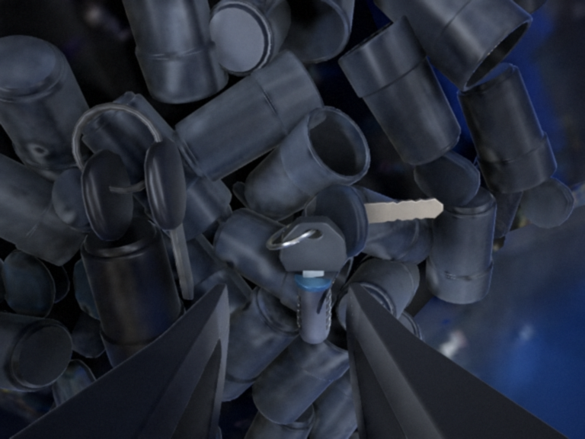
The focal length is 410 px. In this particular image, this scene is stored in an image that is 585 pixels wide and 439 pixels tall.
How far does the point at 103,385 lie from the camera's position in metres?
0.062

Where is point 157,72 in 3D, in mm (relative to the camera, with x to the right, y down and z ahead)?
(-38, -42, 117)

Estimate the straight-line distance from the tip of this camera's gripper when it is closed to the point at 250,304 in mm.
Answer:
24

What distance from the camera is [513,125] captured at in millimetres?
145

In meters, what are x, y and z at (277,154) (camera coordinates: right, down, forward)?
(-0.005, -0.021, 0.131)

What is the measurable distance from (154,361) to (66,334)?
81 mm

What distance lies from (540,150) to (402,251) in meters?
0.061

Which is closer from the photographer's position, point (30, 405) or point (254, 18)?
point (254, 18)

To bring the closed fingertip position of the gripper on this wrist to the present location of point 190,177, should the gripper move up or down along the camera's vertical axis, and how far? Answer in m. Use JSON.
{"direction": "up", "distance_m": 0.035}

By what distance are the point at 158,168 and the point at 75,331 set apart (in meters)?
0.112

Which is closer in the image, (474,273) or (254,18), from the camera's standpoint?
(254,18)

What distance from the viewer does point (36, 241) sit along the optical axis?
0.125 metres

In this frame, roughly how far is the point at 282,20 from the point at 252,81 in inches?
0.84

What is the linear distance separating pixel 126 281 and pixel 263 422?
0.282 feet

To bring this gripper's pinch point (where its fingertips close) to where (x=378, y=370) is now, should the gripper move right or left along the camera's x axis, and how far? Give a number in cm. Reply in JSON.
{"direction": "right", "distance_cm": 1.8}

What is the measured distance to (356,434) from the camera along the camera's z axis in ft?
0.577

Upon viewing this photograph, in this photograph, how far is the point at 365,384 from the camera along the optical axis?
98mm

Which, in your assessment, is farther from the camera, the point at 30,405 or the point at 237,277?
the point at 30,405

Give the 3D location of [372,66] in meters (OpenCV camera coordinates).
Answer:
(0.024, -0.046, 0.124)

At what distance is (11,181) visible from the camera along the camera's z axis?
0.120 metres

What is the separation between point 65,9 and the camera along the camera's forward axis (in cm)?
12.5

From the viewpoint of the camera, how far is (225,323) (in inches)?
4.27

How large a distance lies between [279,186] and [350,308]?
4.6 centimetres

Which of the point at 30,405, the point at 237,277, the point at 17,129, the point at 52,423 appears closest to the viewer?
the point at 52,423

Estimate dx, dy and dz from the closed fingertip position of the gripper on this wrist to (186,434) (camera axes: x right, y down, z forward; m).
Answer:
(-0.022, 0.025, -0.024)

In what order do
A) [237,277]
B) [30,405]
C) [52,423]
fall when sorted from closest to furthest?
[52,423] < [237,277] < [30,405]

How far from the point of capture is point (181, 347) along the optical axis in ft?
0.242
